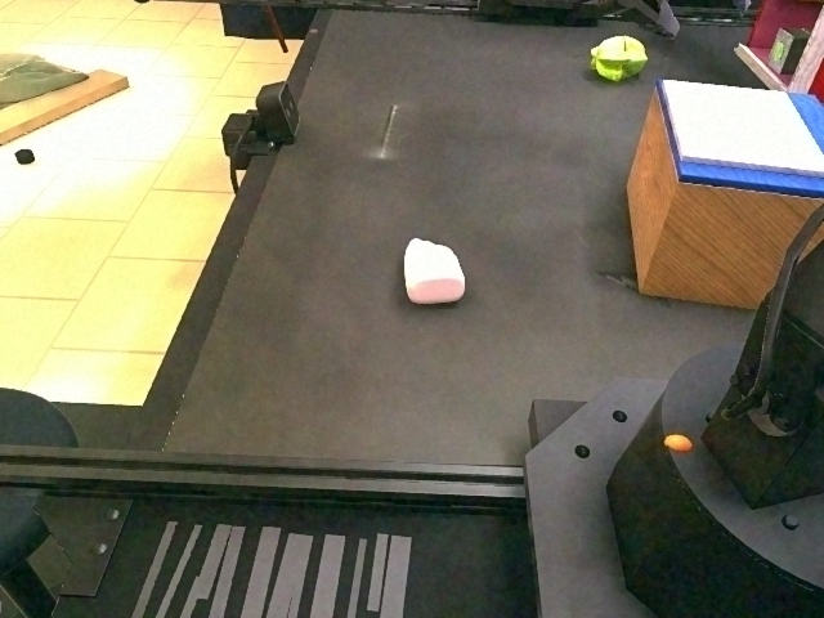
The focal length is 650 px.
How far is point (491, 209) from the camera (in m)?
0.593
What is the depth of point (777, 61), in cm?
67.2
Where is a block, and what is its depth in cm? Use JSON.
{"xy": [668, 227], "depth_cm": 46.5}
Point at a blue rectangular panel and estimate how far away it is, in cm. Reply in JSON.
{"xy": [809, 186], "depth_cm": 43.1}
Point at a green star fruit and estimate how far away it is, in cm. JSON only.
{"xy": [612, 67], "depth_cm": 81.0}
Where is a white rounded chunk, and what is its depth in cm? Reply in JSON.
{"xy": [440, 280], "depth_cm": 47.3}
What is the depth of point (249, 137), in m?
0.669
